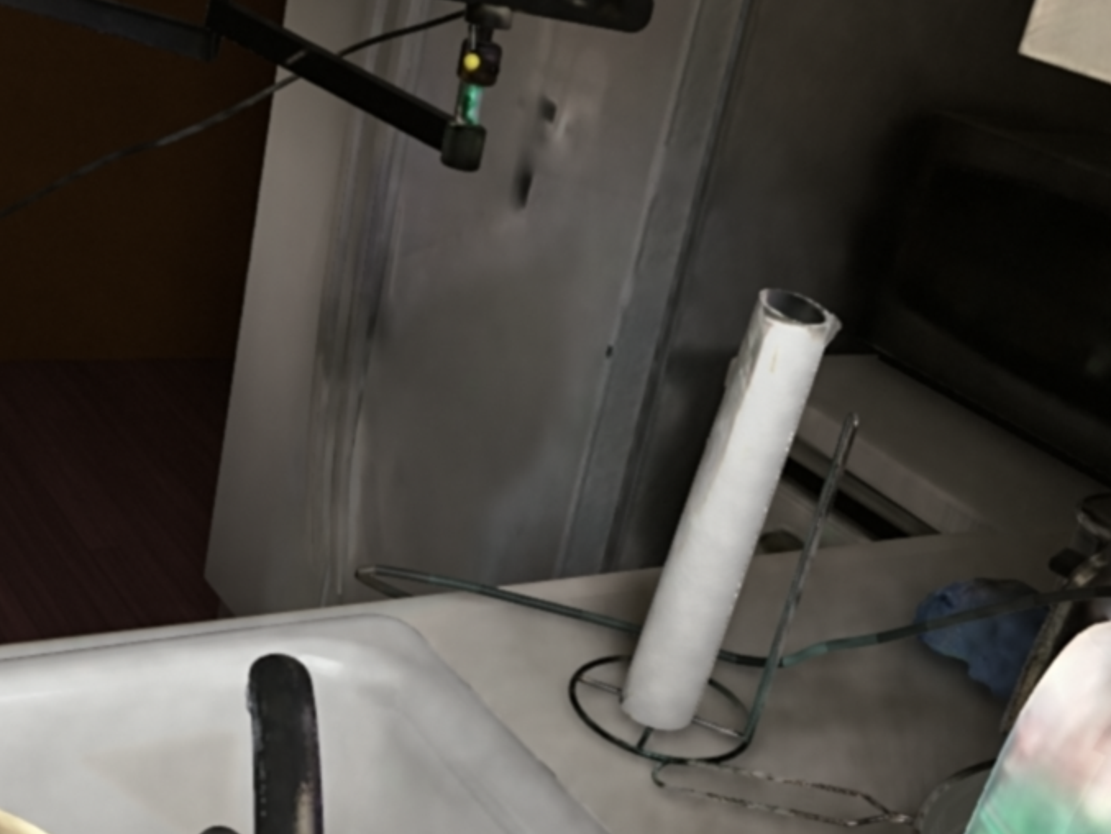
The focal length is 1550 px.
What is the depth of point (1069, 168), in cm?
164.0
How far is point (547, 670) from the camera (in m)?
1.039
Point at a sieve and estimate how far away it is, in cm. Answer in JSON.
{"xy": [965, 792], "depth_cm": 94.1}
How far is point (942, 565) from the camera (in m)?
1.358
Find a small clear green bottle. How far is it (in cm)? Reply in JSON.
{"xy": [1080, 800], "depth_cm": 38.2}
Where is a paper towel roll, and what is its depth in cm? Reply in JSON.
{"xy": [662, 677], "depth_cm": 97.9}
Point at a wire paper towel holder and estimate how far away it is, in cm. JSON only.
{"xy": [780, 632], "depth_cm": 98.0}
